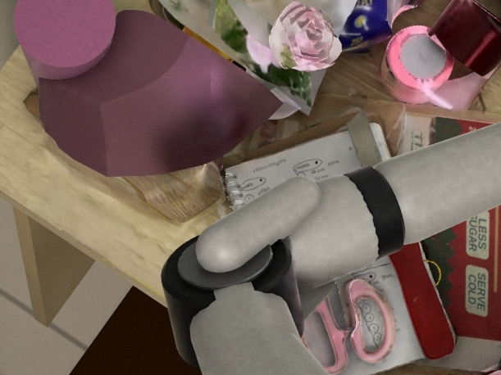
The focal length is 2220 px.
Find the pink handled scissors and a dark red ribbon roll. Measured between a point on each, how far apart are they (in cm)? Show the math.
Pink handled scissors: pixel (362, 288), depth ≈ 180.8 cm
Dark red ribbon roll: pixel (471, 29), depth ≈ 183.2 cm
Offset across the image ≈ 23.2 cm
Depth offset = 183.2 - 180.8 = 2.4 cm
Total distance = sqrt(offset across the image^2 + depth offset^2) = sqrt(23.2^2 + 2.4^2) = 23.3 cm
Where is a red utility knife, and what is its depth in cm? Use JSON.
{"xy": [410, 263], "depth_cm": 180.9}
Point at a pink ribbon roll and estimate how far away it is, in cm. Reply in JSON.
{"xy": [416, 73], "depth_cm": 185.0}
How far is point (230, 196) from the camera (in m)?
1.831
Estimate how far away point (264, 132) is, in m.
1.864
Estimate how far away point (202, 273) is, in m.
1.458
